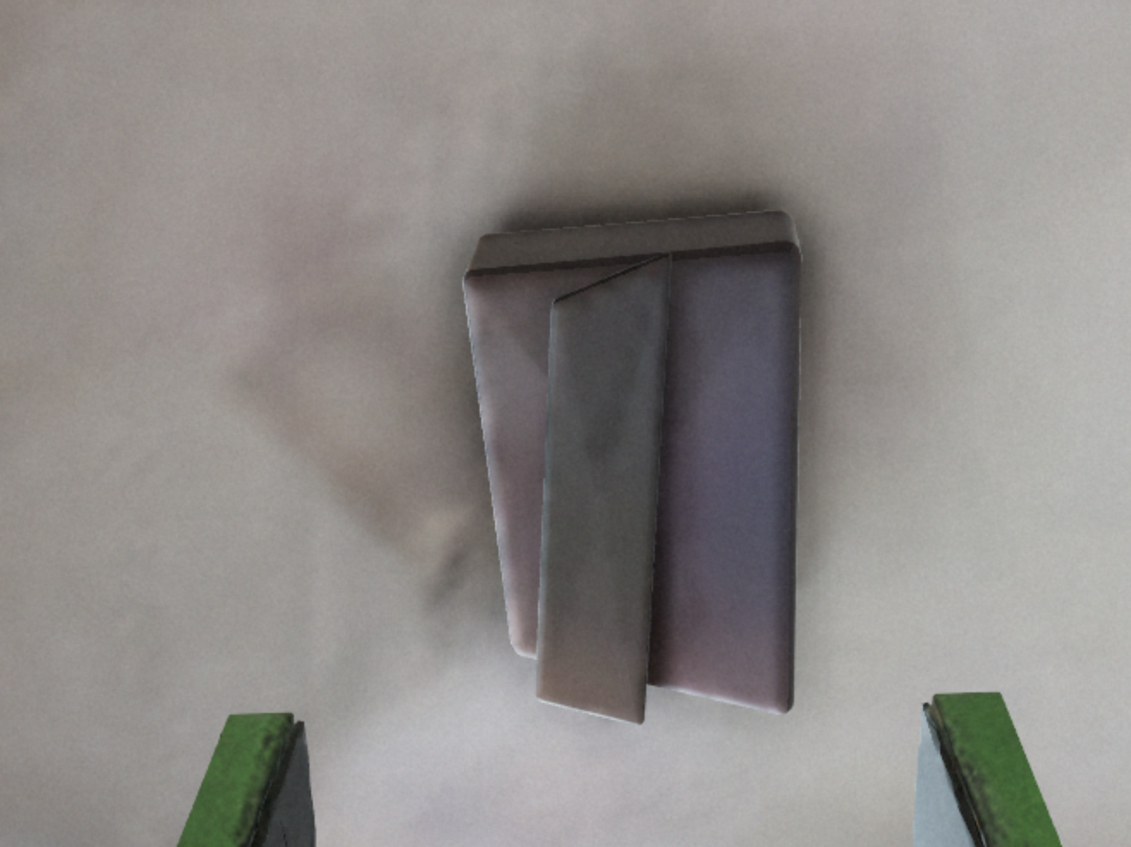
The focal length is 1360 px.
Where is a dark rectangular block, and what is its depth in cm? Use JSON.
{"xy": [643, 463], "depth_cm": 19.8}
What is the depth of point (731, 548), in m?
0.205
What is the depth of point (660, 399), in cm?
19.5
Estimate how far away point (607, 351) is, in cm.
19.3
